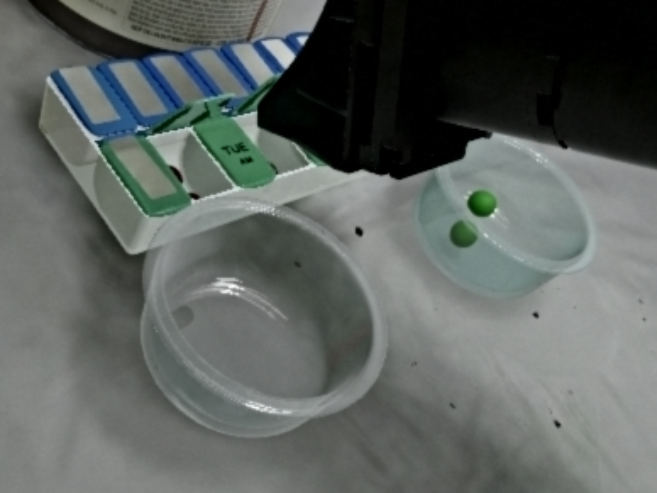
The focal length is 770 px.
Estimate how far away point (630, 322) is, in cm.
47.5
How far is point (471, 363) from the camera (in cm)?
39.9
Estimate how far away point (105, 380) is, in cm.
31.1
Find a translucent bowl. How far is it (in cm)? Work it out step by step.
Location: (214, 326)
Endpoints: (142, 316), (386, 316)
Size in pixels = 386 - 142 = 244 px
Real size ≈ 10.1 cm
Depth = focal length * real size / size in pixels = 770 * 10.1 / 244 = 31.9 cm
